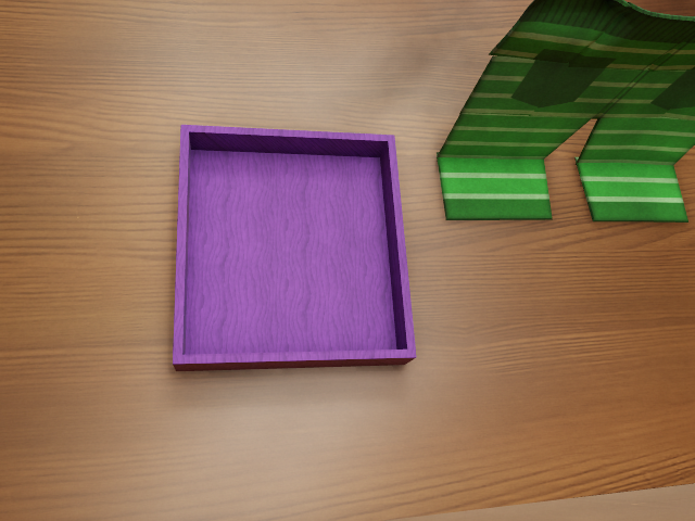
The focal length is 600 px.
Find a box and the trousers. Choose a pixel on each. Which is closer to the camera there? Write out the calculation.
Box: at (273, 246), depth ~ 60.2 cm
Trousers: at (627, 163), depth ~ 72.2 cm
Comparison: 60.2 < 72.2
Answer: box
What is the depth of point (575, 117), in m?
0.63
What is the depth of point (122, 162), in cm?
60.6
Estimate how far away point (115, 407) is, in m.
0.53
